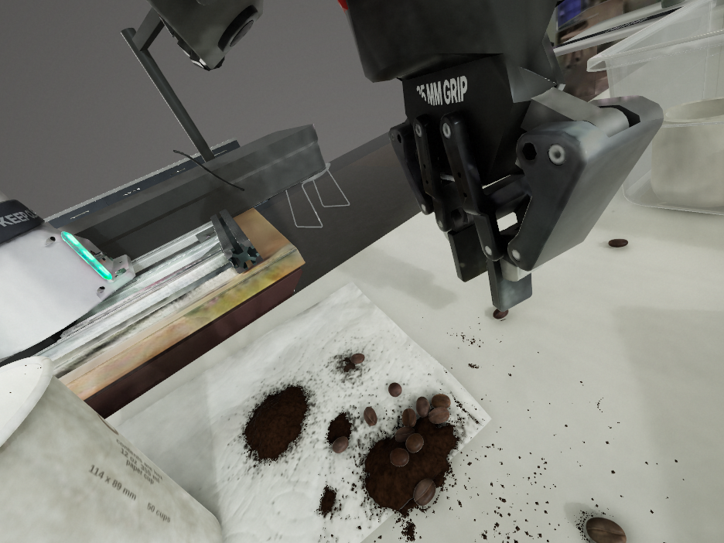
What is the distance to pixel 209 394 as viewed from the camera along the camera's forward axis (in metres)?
0.235

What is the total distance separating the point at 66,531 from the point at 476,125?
183mm

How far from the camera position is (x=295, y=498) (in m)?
0.150

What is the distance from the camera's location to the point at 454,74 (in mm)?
103

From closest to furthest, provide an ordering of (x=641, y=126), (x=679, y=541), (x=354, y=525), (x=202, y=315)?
(x=641, y=126), (x=679, y=541), (x=354, y=525), (x=202, y=315)

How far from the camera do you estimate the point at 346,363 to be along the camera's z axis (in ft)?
0.681

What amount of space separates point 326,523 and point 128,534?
76 millimetres

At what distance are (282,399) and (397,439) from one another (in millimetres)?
83

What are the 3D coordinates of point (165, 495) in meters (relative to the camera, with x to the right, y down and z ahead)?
(-0.081, 0.093, 0.125)

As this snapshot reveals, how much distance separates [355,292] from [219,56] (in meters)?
0.194

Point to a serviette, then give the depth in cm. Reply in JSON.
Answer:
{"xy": [291, 496], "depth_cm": 15.2}

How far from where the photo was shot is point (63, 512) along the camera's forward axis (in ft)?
0.292

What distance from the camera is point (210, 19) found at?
89mm

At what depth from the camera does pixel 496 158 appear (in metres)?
0.106

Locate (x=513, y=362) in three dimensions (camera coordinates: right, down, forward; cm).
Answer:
(8.8, 5.2, 16.4)

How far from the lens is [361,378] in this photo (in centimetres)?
19.3

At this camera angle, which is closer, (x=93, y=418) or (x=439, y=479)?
(x=93, y=418)

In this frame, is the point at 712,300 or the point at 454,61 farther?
the point at 712,300
